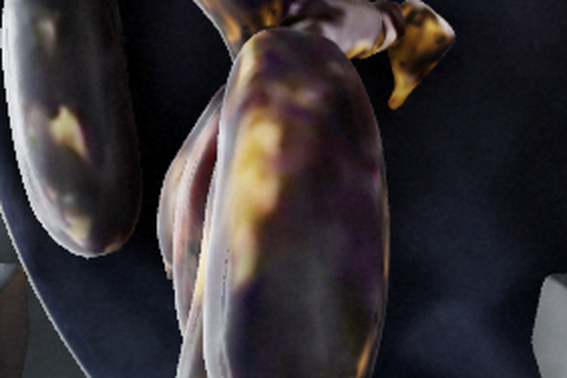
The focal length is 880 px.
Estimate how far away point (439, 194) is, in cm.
20.7
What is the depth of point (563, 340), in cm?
10.3
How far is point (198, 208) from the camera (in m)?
0.189
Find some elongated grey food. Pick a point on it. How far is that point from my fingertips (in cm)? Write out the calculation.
Where the fingertips would meet: pixel (282, 310), depth ≈ 11.2 cm
Elongated grey food: pixel (77, 103), depth ≈ 22.8 cm
Ahead = object depth - fingertip depth = 22.8 - 11.2 = 11.6 cm
Right of the fingertips ≈ -4.6 cm
Down from the fingertips ≈ -5.0 cm
Straight-line distance = √(ahead² + right² + down²) = √(11.6² + (-4.6)² + (-5.0)²) = 13.4 cm
